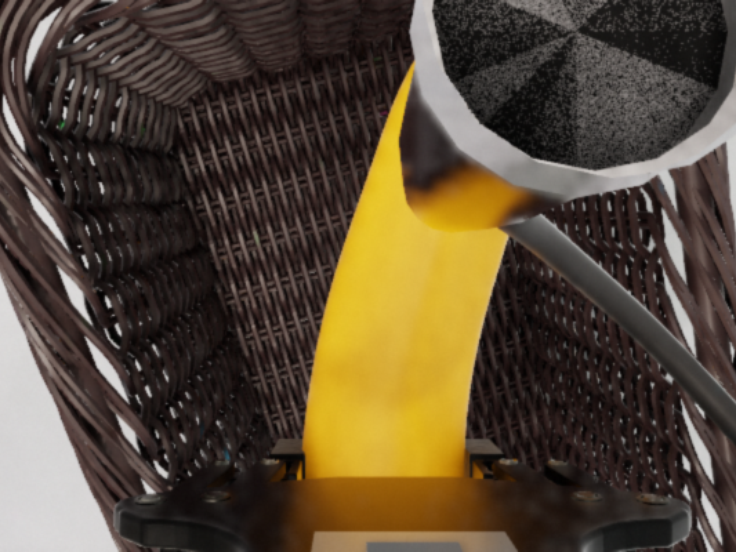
At what distance from the camera does the spot at (x=325, y=79) appear? Answer in a sentence. It's roughly 28.1 centimetres from the lens.
What distance is there between the spot at (x=300, y=414) and the spot at (x=337, y=315)? Tell me briefly. About 16.0 centimetres.
Measure the spot at (x=325, y=79) to the spot at (x=333, y=525), straight line. Answer in a sentence. They're about 20.8 centimetres apart.
What distance is there between the spot at (x=485, y=442) and the spot at (x=111, y=68)? Tell me briefly. Best guess: 14.8 centimetres.
What's the distance to the spot at (x=485, y=442) from the camera position? Answer in a sentence. The camera is 18.3 centimetres from the spot at (x=485, y=442).
How far from the camera would you say the spot at (x=372, y=439) is? Tell me briefly. 16.2 centimetres.
By what amount is the spot at (x=111, y=68) deeper than the spot at (x=333, y=525)? Answer in a sentence. That's about 10.8 centimetres.
what is distance of the spot at (x=337, y=315) to the camera
Tell me briefly. Close to 16.2 centimetres.
